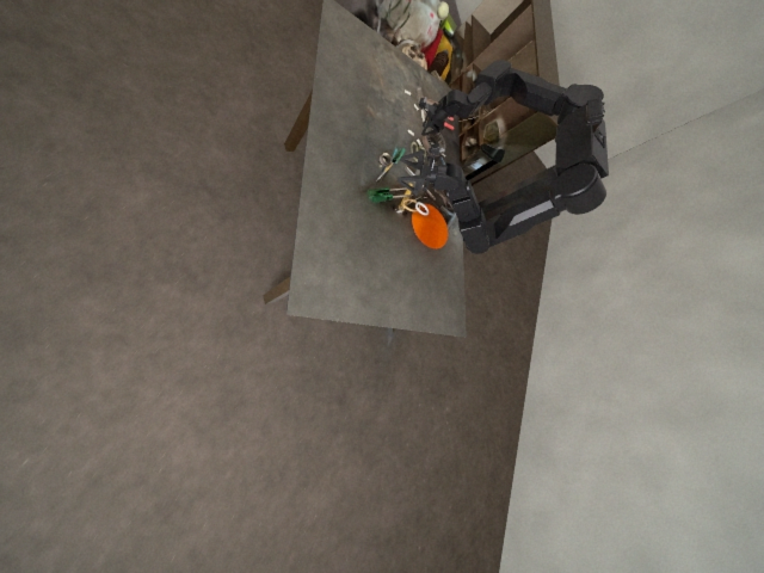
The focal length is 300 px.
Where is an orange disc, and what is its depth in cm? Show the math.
Position in the image: (436, 230)
Opposite edges: (422, 213), (442, 246)
Apparent size = √((442 - 422)² + (246 - 213)²) = 39 px
Physical size ≈ 16.2 cm
Depth = focal length · physical size / apparent size = 300 · 16.2 / 39 = 124.6 cm
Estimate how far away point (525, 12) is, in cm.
201.8
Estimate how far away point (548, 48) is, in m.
1.972
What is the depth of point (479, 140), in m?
2.139
